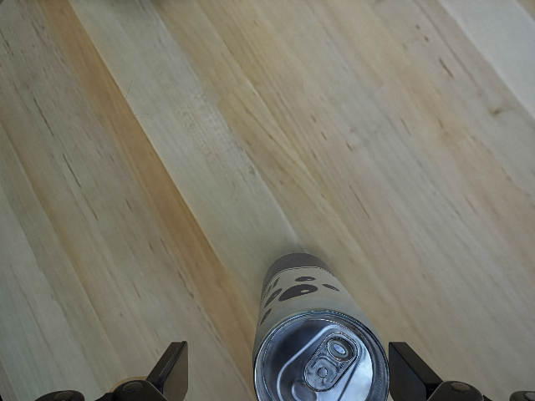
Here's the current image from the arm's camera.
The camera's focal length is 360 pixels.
[request] What's the horizontal offset of point 17,220 from the tool tip in this view, in centimetres?
[reply] 25.7 centimetres to the left
[request] Where does point 53,78 sit, left or right, with respect to the gripper?
[reply] Left
[request] hmm, point 78,10... left of my hand or right?
[reply] Left
[request] How far away does point 78,10 sit from the point where this was shot, in centimetres?
[reply] 33.6 centimetres
